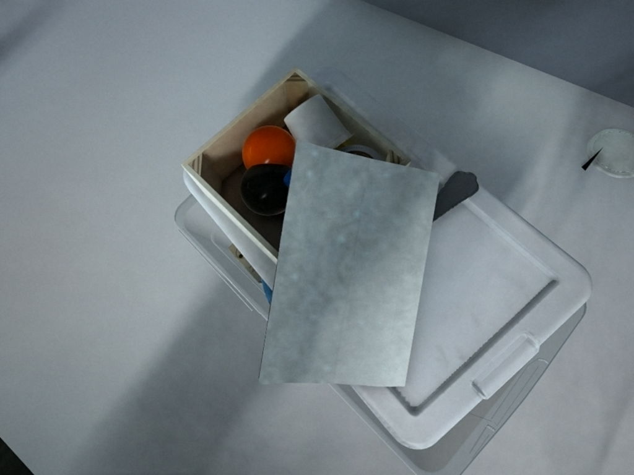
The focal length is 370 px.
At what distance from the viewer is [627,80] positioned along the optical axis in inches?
17.99

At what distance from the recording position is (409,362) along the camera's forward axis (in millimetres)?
304

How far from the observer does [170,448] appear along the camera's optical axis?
0.403 meters

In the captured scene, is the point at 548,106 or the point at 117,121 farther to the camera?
the point at 117,121

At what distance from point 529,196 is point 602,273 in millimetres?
115

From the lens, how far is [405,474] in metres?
0.373

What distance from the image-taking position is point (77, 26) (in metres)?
0.639

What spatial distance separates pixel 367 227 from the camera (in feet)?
0.901

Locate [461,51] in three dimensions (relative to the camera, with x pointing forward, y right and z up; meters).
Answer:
(0.537, 0.209, 0.269)

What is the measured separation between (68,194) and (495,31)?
2.079ft

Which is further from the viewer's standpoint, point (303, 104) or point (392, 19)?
point (392, 19)

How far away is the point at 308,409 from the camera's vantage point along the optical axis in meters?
0.402

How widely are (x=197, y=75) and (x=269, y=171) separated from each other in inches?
14.28

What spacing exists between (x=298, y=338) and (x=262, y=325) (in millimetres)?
183

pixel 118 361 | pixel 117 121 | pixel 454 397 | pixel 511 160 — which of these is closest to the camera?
pixel 454 397

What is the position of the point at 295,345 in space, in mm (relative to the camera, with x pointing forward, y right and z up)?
(263, -16, -77)

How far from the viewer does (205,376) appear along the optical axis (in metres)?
0.424
